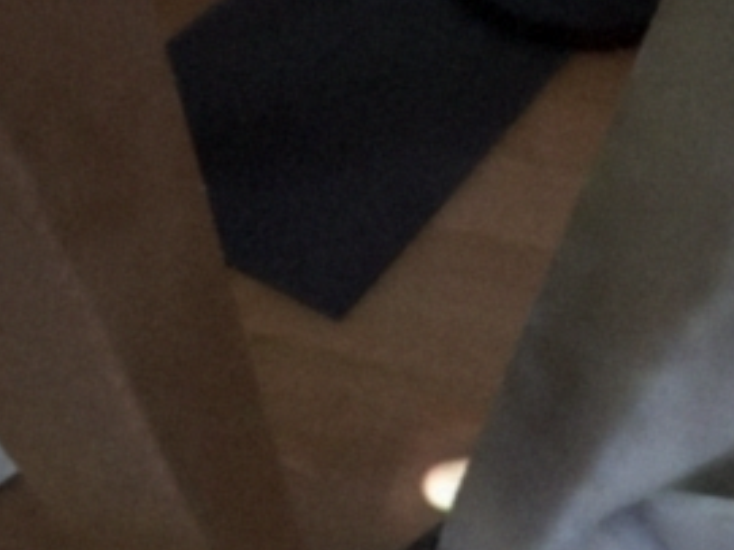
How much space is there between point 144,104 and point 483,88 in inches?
35.17

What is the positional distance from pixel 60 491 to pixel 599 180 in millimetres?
210

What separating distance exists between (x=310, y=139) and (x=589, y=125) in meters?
0.30

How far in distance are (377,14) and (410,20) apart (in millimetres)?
39

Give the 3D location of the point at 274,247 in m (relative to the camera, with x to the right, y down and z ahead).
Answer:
(-0.085, -0.023, 0.929)

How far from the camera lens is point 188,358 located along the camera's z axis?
252mm

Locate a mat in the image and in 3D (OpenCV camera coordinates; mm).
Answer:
(301,125), at (-65, -153, 1040)

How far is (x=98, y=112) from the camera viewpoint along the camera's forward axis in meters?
0.19

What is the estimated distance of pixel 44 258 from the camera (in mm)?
190

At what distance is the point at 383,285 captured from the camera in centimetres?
89.6

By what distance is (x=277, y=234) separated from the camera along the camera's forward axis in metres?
0.94

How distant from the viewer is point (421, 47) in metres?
1.12

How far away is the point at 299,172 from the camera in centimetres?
99.5

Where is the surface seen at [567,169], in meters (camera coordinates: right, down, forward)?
(0.210, -0.108, 0.985)

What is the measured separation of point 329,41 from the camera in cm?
113.1
